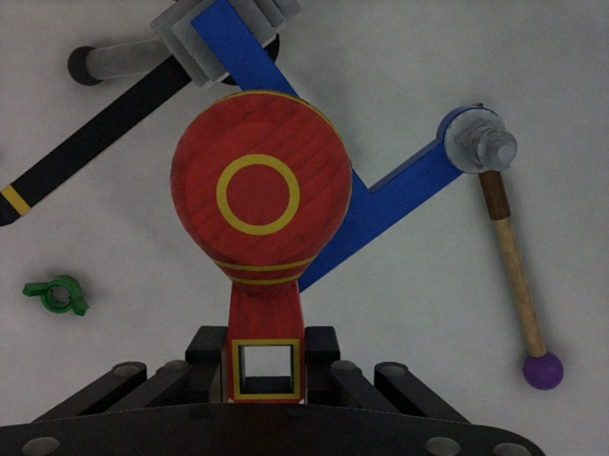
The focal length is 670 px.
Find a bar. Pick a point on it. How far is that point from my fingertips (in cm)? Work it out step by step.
Where the fingertips would meet: at (267, 363), depth: about 16.6 cm
Bar: at (161, 83), depth: about 21.2 cm
Forward = object depth - fingertip depth = 21.2 - 16.6 = 4.6 cm
Right of the fingertips: about -3.6 cm
Down from the fingertips: about -7.9 cm
Distance = sqrt(forward^2 + right^2 + down^2) = sqrt(4.6^2 + (-3.6)^2 + (-7.9)^2) = 9.8 cm
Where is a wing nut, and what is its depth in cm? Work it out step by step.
Location: (77, 304)
Opposite edges: (23, 289), (82, 296)
Size in the image = sqrt((82 - 23)^2 + (296 - 289)^2) = 59 px
True size: about 3.0 cm
Depth = focal length * true size / size in the image = 670 * 3.0 / 59 = 34.1 cm
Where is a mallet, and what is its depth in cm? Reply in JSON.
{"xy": [545, 375], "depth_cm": 35.6}
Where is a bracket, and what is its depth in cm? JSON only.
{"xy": [373, 211], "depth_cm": 20.3}
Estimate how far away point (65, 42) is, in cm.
32.7
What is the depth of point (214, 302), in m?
0.361
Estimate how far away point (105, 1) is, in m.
0.323
